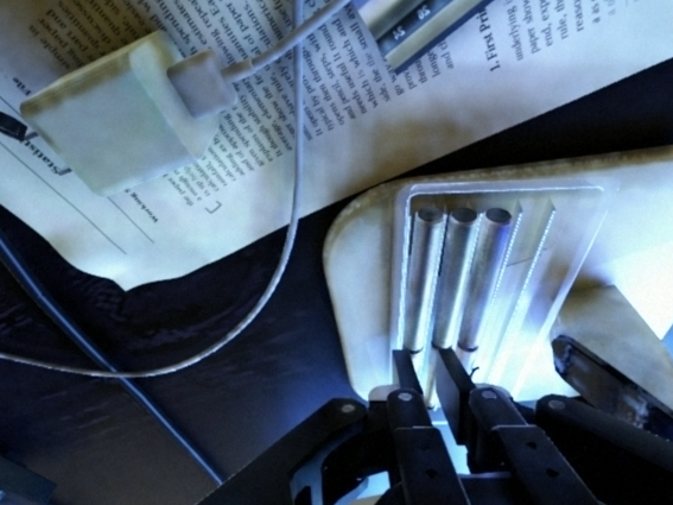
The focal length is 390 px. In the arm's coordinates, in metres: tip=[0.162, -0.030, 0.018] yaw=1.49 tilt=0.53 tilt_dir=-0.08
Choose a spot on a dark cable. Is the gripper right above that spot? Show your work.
Dark cable: at (44, 298)
Going straight down, the gripper lands at: (416, 341)
Error right in the image: about -0.176 m
Error up in the image: about 0.015 m
Image right, in the arm's axes = (cos(yaw), sin(yaw)) = (cos(1.49), sin(1.49)) = (0.081, 0.997)
Image up, in the arm's axes = (-sin(yaw), cos(yaw)) = (-0.997, 0.081)
Move = error right * image right + error up * image up = -0.176 * (0.081, 0.997) + 0.015 * (-0.997, 0.081) = (-0.029, -0.174) m
Goal = tip + move = (0.162, -0.030) + (-0.029, -0.174) = (0.133, -0.204) m
Length of the move = sqrt((-0.029)^2 + (-0.174)^2) = 0.176 m
Lined up (within 0.02 m)? 0.176 >= 0.02, so no
